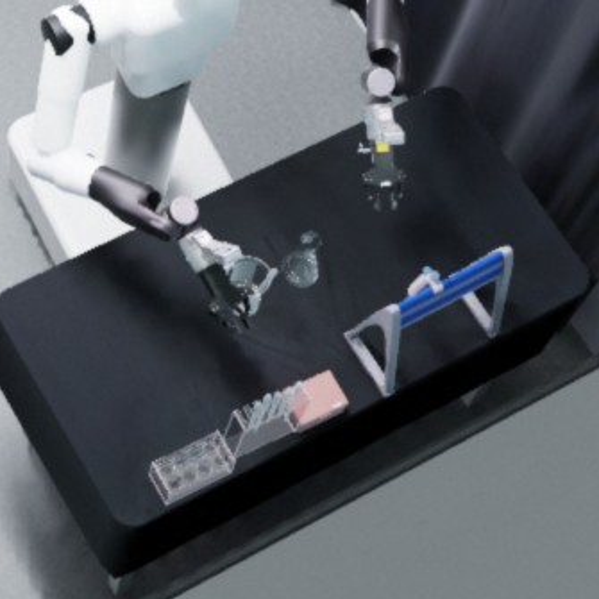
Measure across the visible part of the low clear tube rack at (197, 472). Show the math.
True span ≈ 17.1 cm
Edges: (154, 486), (228, 448)
Apparent span = √((228 - 154)² + (486 - 448)²) = 83 px
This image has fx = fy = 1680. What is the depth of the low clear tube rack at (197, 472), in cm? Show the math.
Depth = focal length · true span / apparent span = 1680 · 17.1 / 83 = 346.1 cm
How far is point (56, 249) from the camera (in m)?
4.279
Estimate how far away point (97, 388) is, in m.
3.526
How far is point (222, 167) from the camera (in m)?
4.306
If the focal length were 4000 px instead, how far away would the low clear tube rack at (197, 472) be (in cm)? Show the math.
Depth = focal length · true span / apparent span = 4000 · 17.1 / 83 = 824.1 cm
